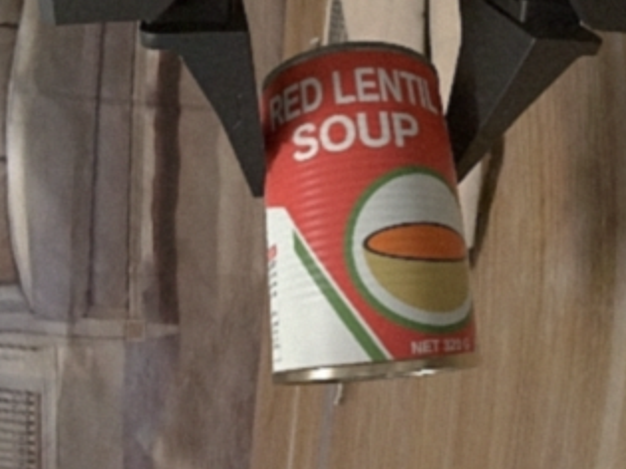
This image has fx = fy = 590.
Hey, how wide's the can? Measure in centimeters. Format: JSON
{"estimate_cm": 6.1}
